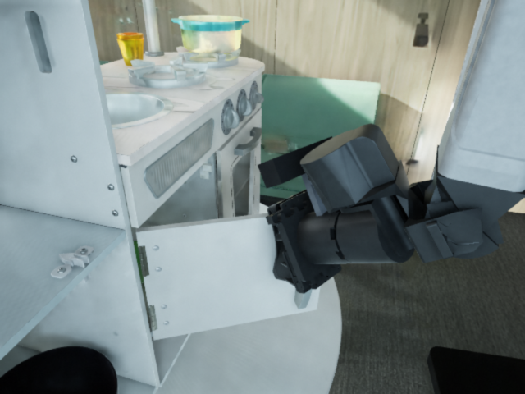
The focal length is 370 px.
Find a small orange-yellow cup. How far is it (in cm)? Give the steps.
Position in the image: (130, 48)
Edges: (120, 49), (143, 49)
Size in pixels = 143 - 120 = 23 px
Physical size: about 4.2 cm
Distance from the camera = focal length * physical size / size in pixels = 370 * 4.2 / 23 = 67.6 cm
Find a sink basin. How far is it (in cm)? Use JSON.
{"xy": [122, 103], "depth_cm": 55.8}
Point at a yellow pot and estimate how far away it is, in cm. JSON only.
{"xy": [196, 28], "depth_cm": 70.2}
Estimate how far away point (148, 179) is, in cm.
41.0
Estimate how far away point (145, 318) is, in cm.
47.8
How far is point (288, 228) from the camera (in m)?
0.385
